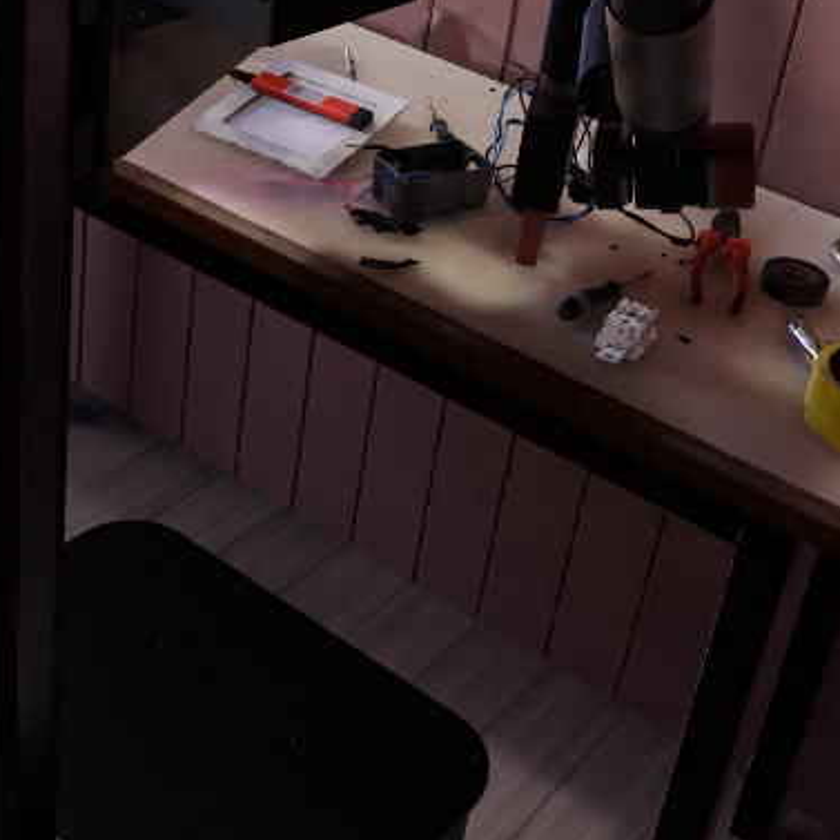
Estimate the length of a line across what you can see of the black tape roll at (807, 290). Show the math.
Actual span: about 6.5 cm
Opposite edges: (761, 274), (828, 291)
Apparent span = sqrt((828 - 761)^2 + (291 - 274)^2) = 69 px
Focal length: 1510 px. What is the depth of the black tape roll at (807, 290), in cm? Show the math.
Depth = focal length * actual span / apparent span = 1510 * 6.5 / 69 = 142.2 cm
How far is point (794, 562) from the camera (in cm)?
128.9
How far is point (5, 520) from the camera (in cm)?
107.0
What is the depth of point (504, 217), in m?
1.510
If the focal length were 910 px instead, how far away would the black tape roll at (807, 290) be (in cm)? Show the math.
Depth = focal length * actual span / apparent span = 910 * 6.5 / 69 = 85.7 cm
